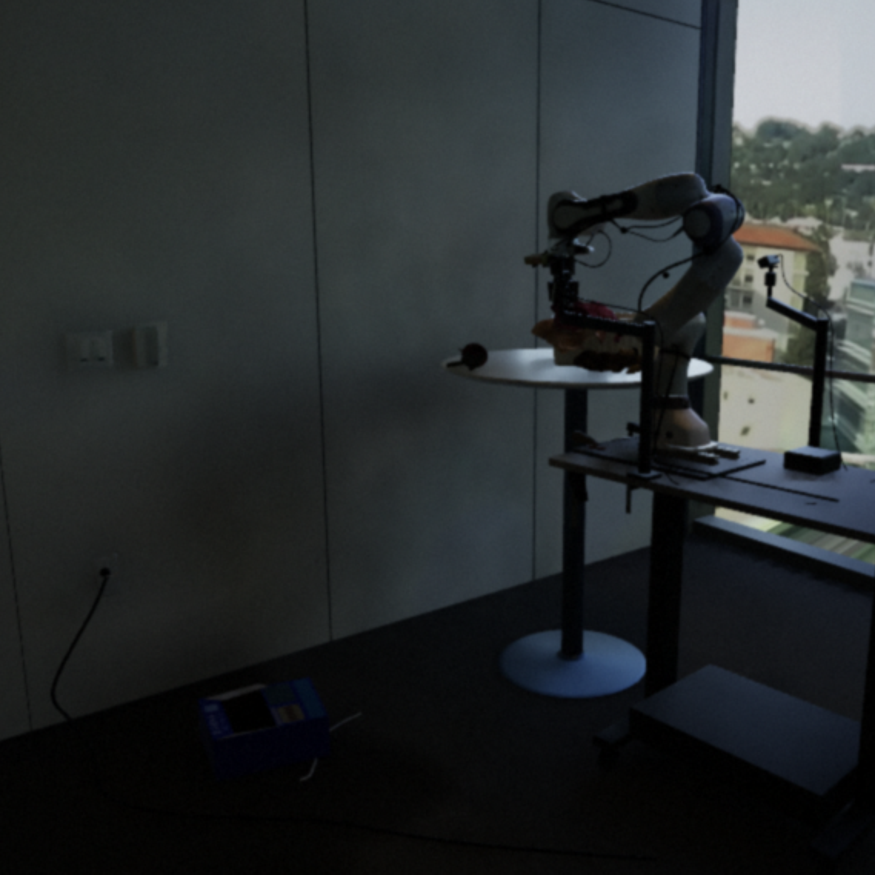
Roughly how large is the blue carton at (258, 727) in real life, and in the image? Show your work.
Actual size ~ 37.2 cm
Edges: (201, 741), (327, 712)
Size in pixels = sqrt((327 - 201)**2 + (741 - 712)**2) = 129 px
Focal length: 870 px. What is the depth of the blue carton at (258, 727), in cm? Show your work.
Distance from the camera = focal length * actual size / size in pixels = 870 * 37.2 / 129 = 250.9 cm
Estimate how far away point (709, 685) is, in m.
2.598
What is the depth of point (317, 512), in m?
3.149
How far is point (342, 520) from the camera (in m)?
3.220
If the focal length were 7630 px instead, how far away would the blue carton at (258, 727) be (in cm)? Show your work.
Distance from the camera = focal length * actual size / size in pixels = 7630 * 37.2 / 129 = 2200.3 cm
